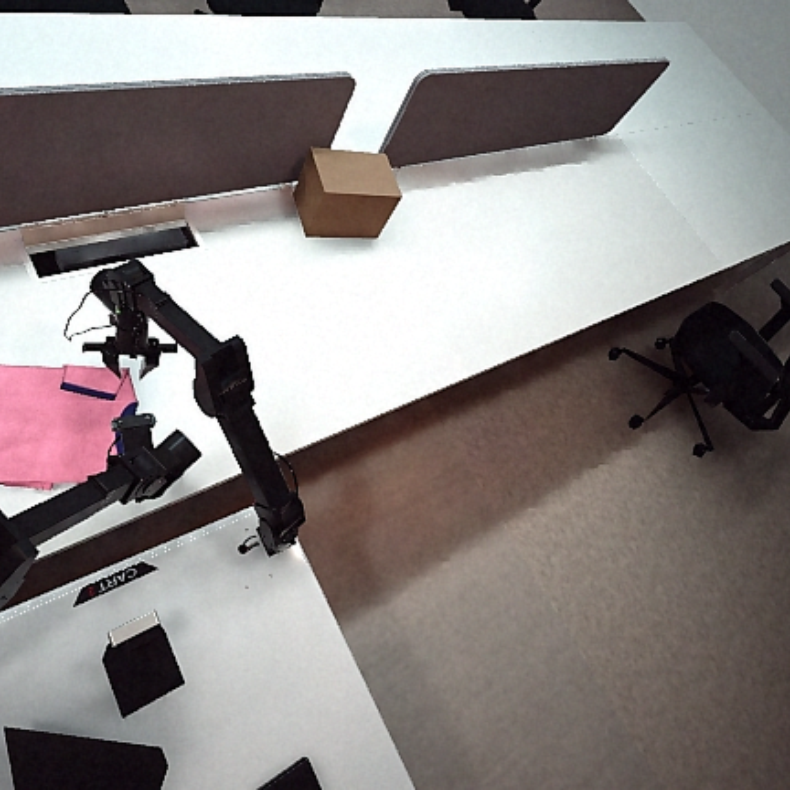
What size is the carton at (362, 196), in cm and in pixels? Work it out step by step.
Actual span ≈ 28.7 cm
Endpoints: (294, 190), (400, 200)
Span in pixels = √((400 - 294)² + (200 - 190)²) = 106 px
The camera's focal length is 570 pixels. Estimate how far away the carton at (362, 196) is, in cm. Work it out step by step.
Depth = focal length · actual span / span in pixels = 570 · 28.7 / 106 = 154.3 cm
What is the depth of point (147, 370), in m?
1.11
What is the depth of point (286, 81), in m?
1.24
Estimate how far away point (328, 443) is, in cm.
212.8
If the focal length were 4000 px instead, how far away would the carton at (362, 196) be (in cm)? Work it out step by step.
Depth = focal length · actual span / span in pixels = 4000 · 28.7 / 106 = 1083.0 cm
